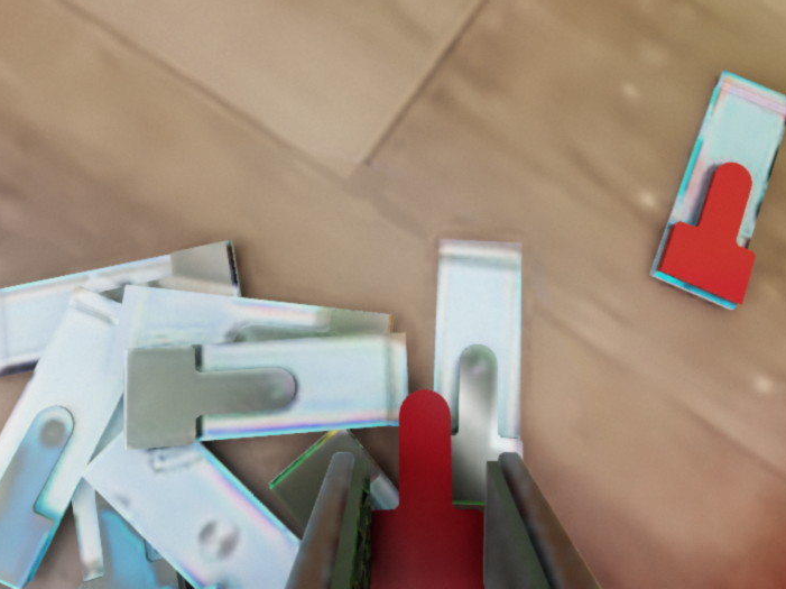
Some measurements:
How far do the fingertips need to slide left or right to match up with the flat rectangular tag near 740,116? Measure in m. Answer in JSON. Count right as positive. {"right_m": 0.092}
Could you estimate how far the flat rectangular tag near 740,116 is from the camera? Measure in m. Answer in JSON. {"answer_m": 0.105}
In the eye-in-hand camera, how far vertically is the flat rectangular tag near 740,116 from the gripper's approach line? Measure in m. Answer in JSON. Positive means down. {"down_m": -0.085}
